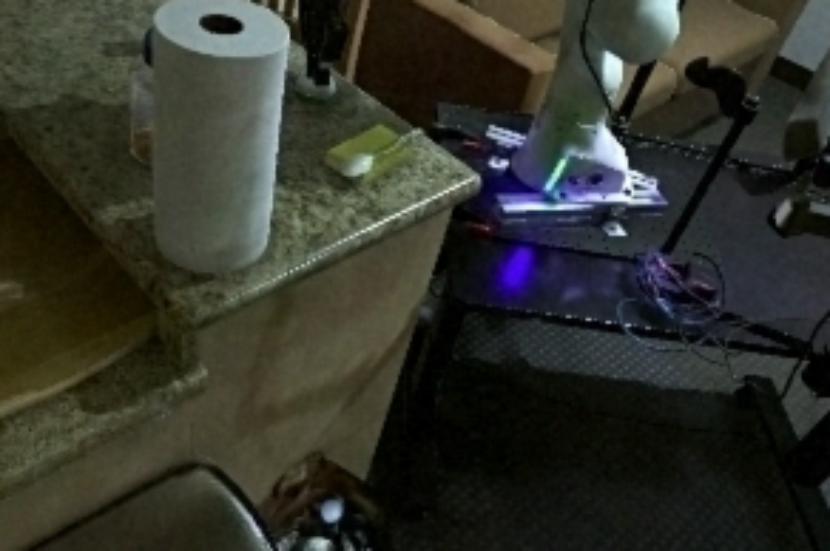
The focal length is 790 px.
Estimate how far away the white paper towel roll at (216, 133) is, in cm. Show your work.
Actual span ≈ 12.7 cm
Edge pixels: (154, 133), (278, 133)
Apparent span = 278 − 154 = 124 px
Distance from the camera = focal length × actual span ÷ apparent span = 790 × 12.7 ÷ 124 = 80.9 cm
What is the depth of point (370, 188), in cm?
107.2
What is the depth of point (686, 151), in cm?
167.9
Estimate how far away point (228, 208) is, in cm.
84.5
